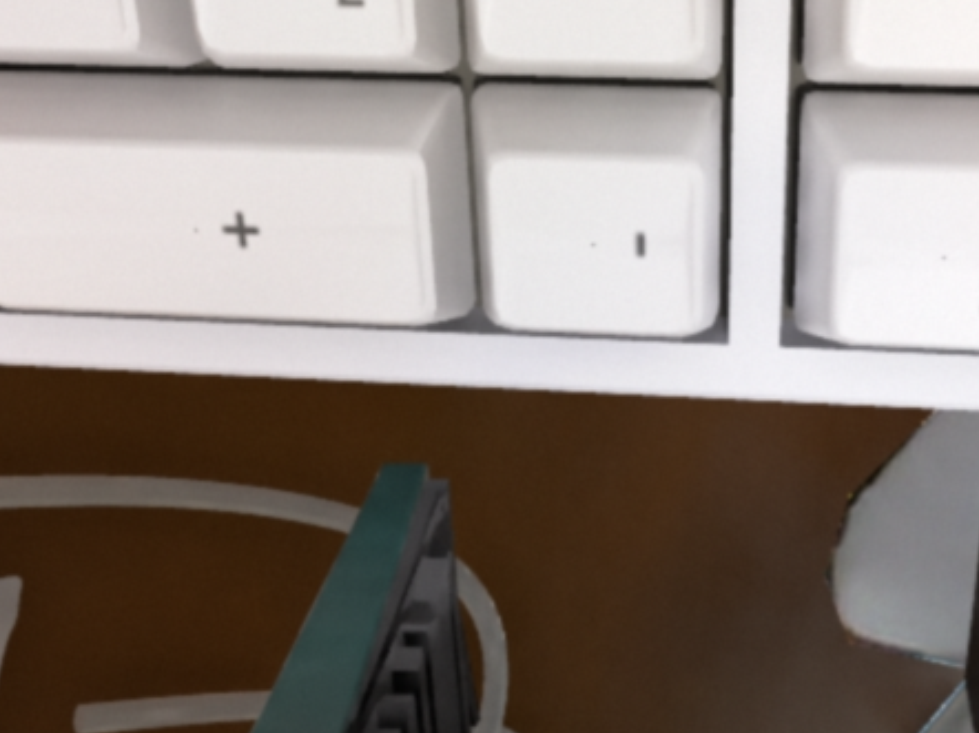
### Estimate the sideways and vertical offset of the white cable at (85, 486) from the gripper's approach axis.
left by 9.1 cm and down by 3.1 cm

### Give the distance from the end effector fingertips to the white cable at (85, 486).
11.7 cm

